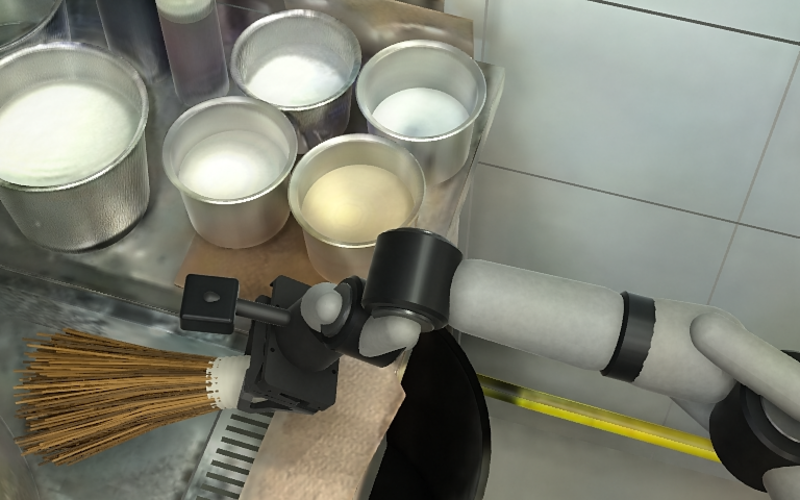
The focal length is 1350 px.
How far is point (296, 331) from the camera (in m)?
1.057
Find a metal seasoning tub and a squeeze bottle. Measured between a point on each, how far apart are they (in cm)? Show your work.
Metal seasoning tub: pixel (222, 170), depth ≈ 128.1 cm
Squeeze bottle: pixel (194, 68), depth ≈ 134.4 cm
Difference across the image ≈ 11.1 cm
Depth difference = 134.4 - 128.1 = 6.3 cm
Straight-line distance = sqrt(difference across the image^2 + depth difference^2) = sqrt(11.1^2 + 6.3^2) = 12.8 cm
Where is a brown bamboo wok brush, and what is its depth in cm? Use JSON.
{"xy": [114, 383], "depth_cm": 114.8}
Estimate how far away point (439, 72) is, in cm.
134.3
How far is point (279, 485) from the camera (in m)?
1.168
